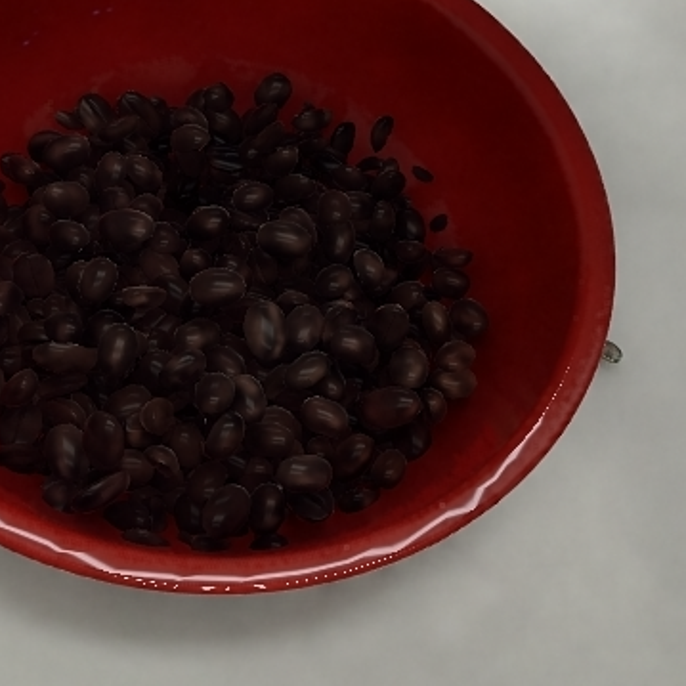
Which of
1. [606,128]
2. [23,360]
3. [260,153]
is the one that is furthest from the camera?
[606,128]

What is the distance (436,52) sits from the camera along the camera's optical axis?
26.5 centimetres

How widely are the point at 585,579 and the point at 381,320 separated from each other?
0.08 meters

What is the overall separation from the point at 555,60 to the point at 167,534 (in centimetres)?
18.8

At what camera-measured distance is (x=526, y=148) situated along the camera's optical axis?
0.25 m

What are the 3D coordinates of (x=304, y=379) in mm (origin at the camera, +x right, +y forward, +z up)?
(-8, 235, -8)

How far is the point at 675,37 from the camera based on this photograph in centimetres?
34.3

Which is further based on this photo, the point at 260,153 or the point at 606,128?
the point at 606,128

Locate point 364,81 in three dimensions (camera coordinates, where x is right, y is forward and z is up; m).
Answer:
(0.005, 0.279, 0.065)

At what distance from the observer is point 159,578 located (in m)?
0.18

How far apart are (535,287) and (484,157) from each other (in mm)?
38

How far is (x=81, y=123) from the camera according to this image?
0.28 m

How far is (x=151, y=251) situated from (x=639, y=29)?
177 millimetres

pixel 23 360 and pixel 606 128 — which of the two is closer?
pixel 23 360

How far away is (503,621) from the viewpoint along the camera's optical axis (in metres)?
0.25

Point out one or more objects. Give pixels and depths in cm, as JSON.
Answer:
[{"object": "red bowl", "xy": [509, 150], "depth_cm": 25.8}]

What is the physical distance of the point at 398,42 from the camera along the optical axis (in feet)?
0.88

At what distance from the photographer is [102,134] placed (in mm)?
266
